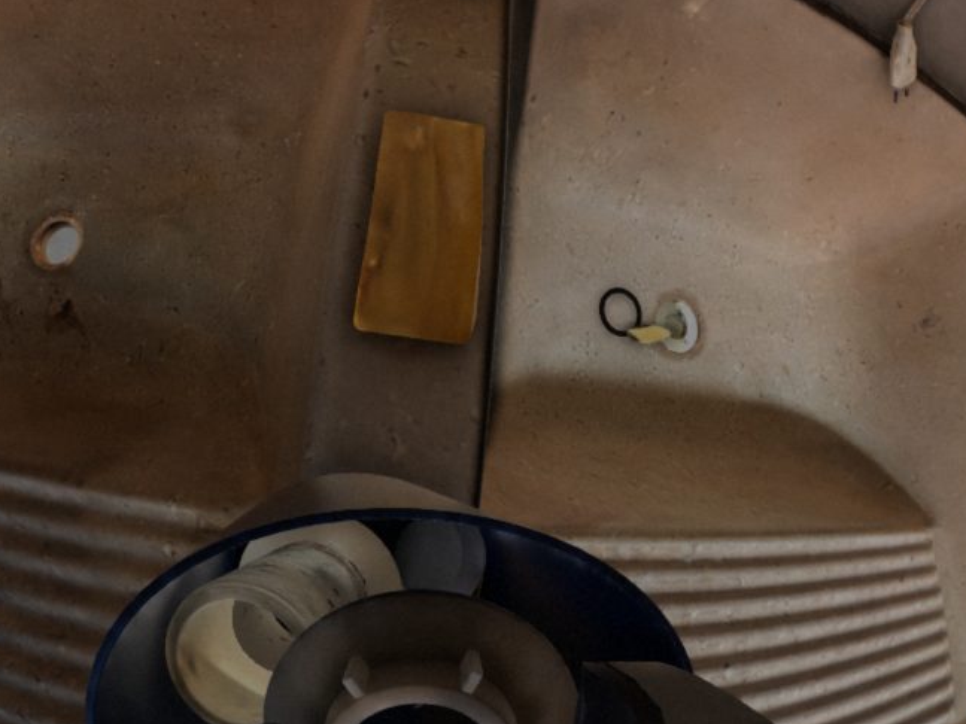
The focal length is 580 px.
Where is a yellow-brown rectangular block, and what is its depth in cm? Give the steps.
Location: (425, 169)
Opposite edges: (369, 219), (481, 235)
Span in the image = √((481 - 369)² + (235 - 219)²) = 113 px
Real span ≈ 4.4 cm
Distance from the camera = focal length · real span / span in the image = 580 · 4.4 / 113 = 22.6 cm
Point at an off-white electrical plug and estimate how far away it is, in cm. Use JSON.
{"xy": [908, 48], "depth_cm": 27.2}
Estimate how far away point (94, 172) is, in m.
0.48
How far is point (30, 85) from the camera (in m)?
0.42
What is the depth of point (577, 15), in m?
0.35
